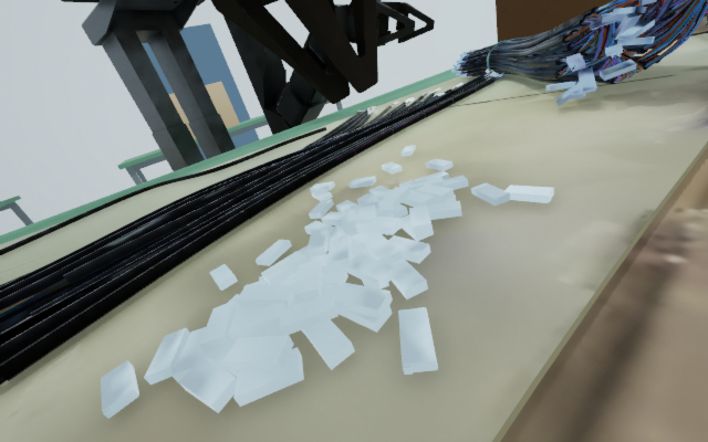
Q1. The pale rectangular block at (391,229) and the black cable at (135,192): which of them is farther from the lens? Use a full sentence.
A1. When the pale rectangular block at (391,229) and the black cable at (135,192) are compared by camera distance, the farther is the black cable.

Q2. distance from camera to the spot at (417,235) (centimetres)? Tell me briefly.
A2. The spot at (417,235) is at a depth of 9.1cm.

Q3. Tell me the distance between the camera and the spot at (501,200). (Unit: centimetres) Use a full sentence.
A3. In this image, the depth of the spot at (501,200) is roughly 9.7cm.

